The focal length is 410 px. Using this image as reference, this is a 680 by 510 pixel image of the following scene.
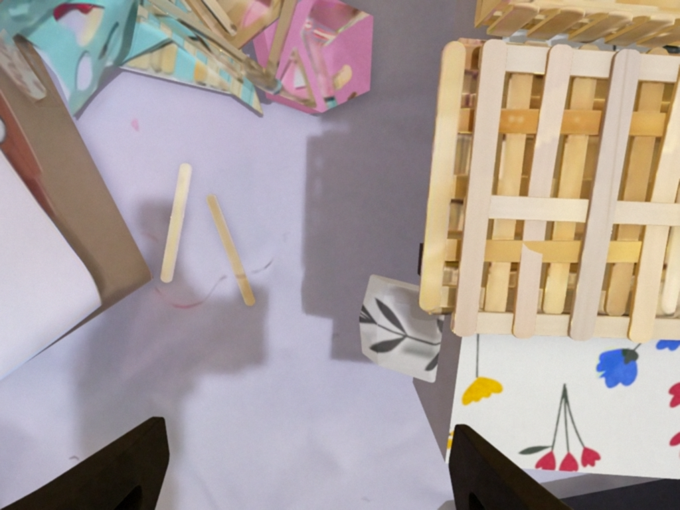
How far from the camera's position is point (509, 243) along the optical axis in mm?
166

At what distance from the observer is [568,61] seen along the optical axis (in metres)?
0.152

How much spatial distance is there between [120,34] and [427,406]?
33.1cm

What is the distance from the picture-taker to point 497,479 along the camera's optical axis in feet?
0.253

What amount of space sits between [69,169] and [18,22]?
99mm

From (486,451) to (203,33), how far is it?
0.316 metres

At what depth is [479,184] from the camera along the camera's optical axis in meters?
0.159

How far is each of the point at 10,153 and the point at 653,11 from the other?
331 millimetres

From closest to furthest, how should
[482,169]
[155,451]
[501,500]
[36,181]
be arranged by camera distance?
1. [501,500]
2. [155,451]
3. [482,169]
4. [36,181]

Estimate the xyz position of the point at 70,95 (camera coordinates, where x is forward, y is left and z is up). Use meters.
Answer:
(0.322, 0.211, 0.125)

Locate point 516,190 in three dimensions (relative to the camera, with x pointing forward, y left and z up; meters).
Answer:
(0.164, -0.071, 0.026)

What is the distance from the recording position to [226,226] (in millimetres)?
357

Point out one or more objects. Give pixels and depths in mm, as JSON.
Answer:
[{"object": "tan stick", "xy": [226, 241], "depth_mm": 359}, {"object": "pale stick", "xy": [167, 266], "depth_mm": 361}, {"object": "light wooden stick lattice panel", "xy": [475, 210], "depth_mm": 160}]

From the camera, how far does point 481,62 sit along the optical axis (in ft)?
0.495

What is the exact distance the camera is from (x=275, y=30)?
11.47 inches

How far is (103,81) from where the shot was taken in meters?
0.322

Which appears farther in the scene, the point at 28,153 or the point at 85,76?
the point at 85,76

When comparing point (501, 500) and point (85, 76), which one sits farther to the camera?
point (85, 76)
